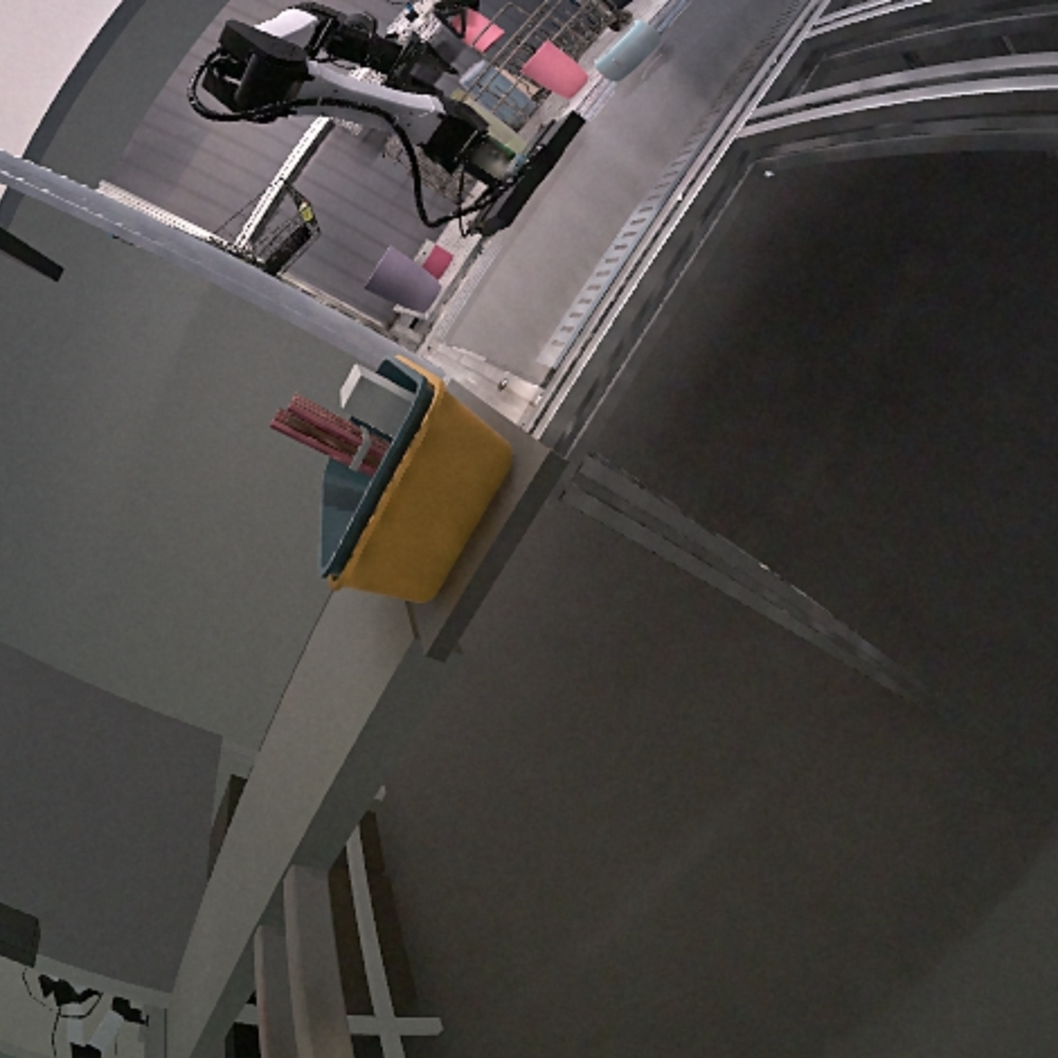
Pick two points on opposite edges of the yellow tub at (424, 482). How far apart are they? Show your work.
Physical span ≈ 10.8 cm
Opposite edges: (395, 598), (457, 400)
Apparent span = √((457 − 395)² + (598 − 400)²) = 207 px
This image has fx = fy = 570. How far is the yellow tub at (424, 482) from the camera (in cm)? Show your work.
Depth = focal length × physical span ÷ apparent span = 570 × 10.8 ÷ 207 = 29.7 cm
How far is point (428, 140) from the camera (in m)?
0.604
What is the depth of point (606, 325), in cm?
28.0
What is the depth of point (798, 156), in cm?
23.1
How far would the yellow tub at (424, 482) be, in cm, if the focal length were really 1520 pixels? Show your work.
Depth = focal length × physical span ÷ apparent span = 1520 × 10.8 ÷ 207 = 79.3 cm
